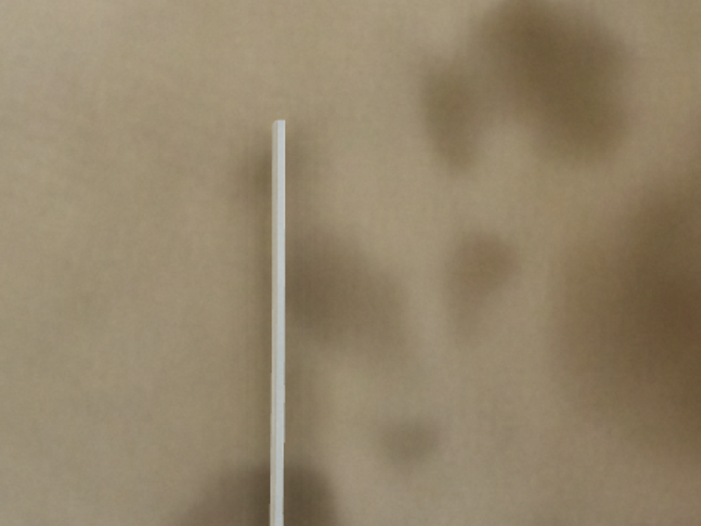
The scene depth at pixel (275, 318) is 0.11 m.
The white cable tie at pixel (278, 132) is at a depth of 0.11 m.
The depth of pixel (274, 461) is 0.11 m.
The real-world distance between the white cable tie at pixel (278, 132) and pixel (279, 412) is approximately 0.04 m.
The range from the camera to pixel (274, 455) is 0.11 m.
Straight-line distance, pixel (274, 461) to pixel (276, 303): 0.02 m.
The range from the camera to pixel (276, 303) is 0.11 m.
